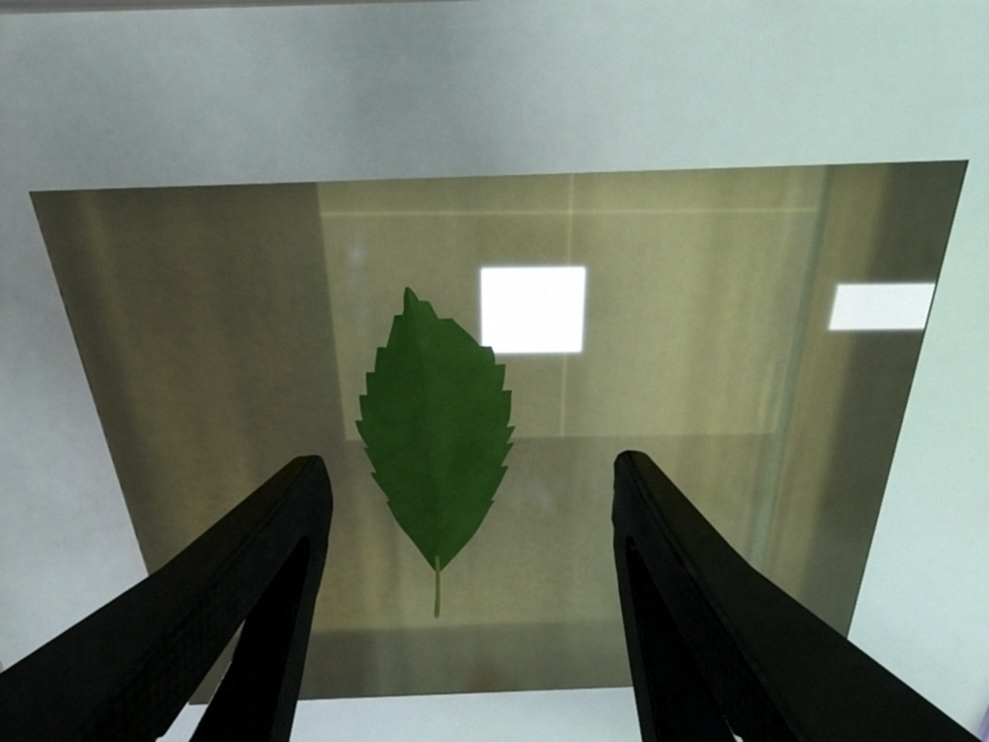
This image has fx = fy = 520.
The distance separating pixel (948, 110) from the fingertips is 5 inches.
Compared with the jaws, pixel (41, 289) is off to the left.
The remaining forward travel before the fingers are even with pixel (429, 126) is 2 inches.
